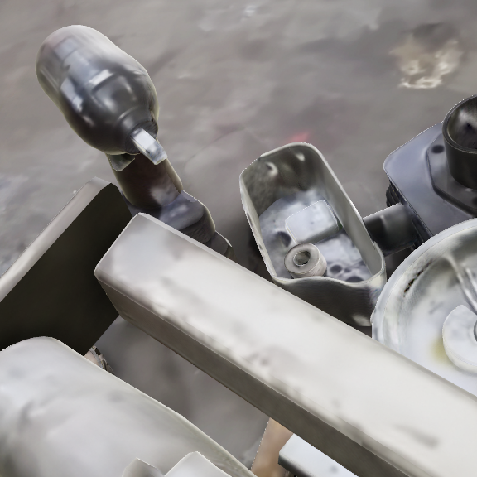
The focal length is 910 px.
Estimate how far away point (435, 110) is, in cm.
90.9
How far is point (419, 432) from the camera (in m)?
0.25
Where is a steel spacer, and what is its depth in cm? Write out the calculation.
Location: (295, 264)
Endpoints: (284, 262), (324, 258)
Size in pixels = sqrt((324 - 284)^2 + (262 - 258)^2) = 40 px
True size ≈ 3.6 cm
Depth = focal length * true size / size in pixels = 910 * 3.6 / 40 = 81.9 cm
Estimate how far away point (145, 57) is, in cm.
111.5
